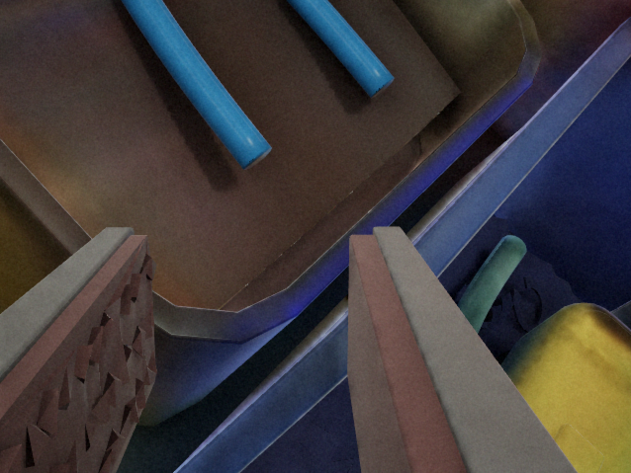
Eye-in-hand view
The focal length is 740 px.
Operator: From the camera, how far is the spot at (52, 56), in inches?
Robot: 6.6 in
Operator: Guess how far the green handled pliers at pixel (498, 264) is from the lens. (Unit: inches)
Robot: 8.5 in
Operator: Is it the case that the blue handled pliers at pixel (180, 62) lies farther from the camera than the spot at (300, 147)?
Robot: no
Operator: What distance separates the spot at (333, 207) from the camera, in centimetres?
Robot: 21.3 cm
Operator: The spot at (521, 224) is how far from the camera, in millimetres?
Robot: 246 mm
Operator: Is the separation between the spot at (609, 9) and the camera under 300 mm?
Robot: yes
